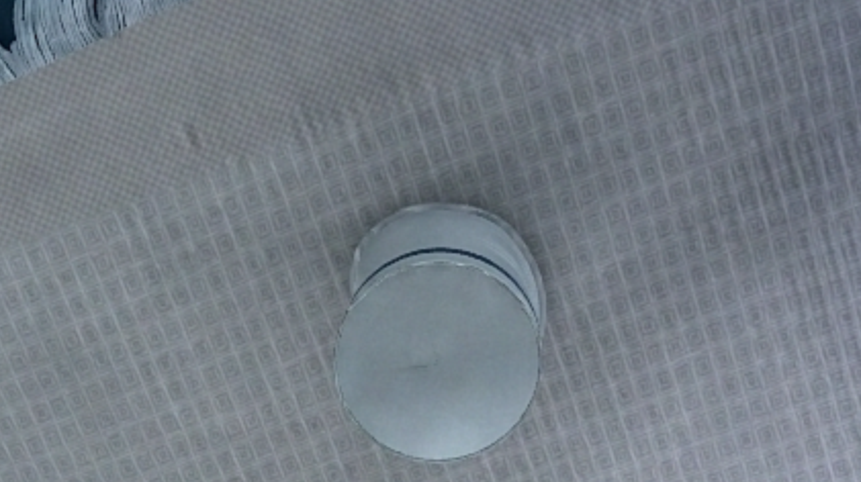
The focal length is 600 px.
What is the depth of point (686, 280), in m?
0.224
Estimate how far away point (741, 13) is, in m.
0.209
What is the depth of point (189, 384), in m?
0.234
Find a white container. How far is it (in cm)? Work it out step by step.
Position in the image: (475, 315)
Endpoints: (339, 325), (541, 340)
Apparent size = sqrt((541 - 339)^2 + (340 - 325)^2) = 203 px
True size: about 4.9 cm
Distance = focal length * true size / apparent size = 600 * 4.9 / 203 = 14.5 cm
